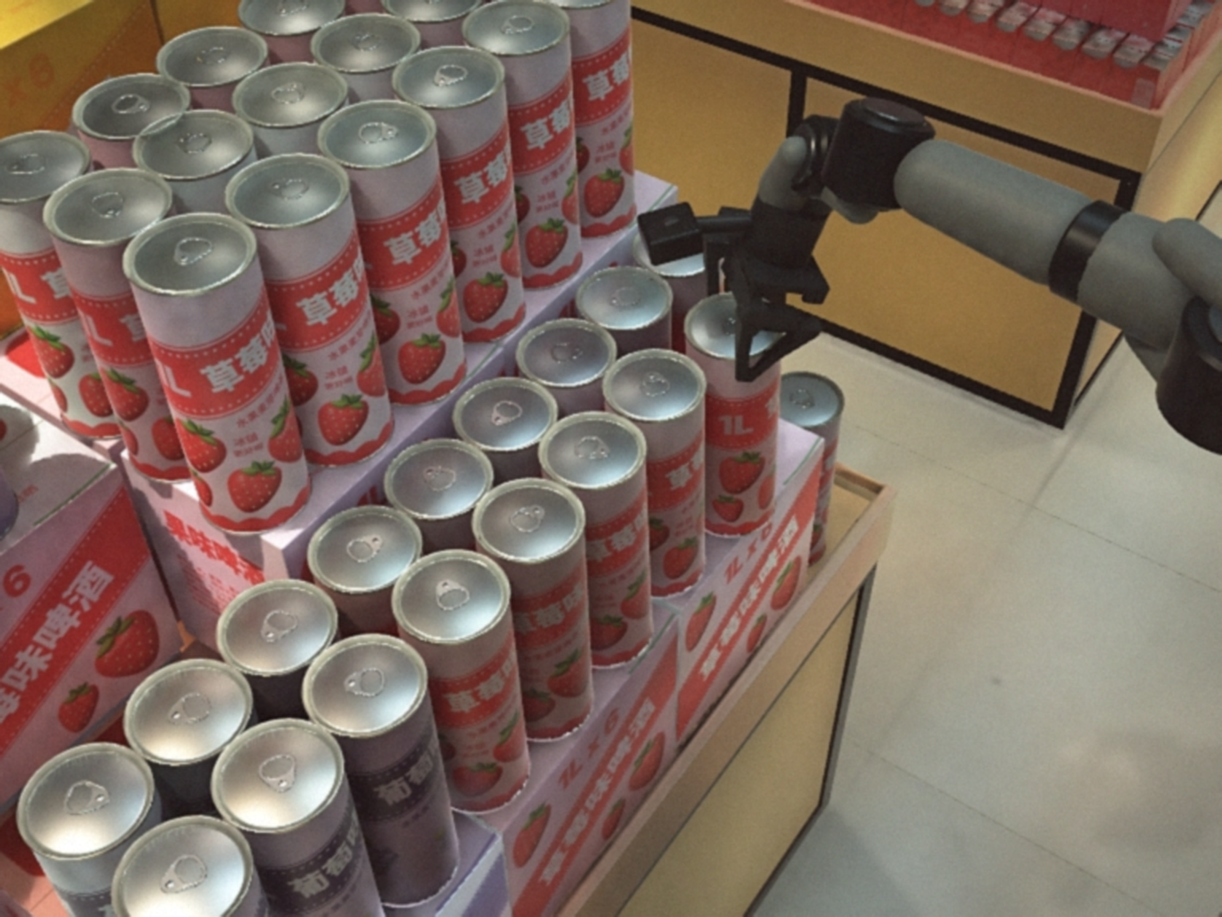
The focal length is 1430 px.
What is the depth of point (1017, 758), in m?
2.13
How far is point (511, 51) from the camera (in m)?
1.03
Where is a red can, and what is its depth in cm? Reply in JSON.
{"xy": [220, 371], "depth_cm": 89.5}
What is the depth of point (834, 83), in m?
2.40
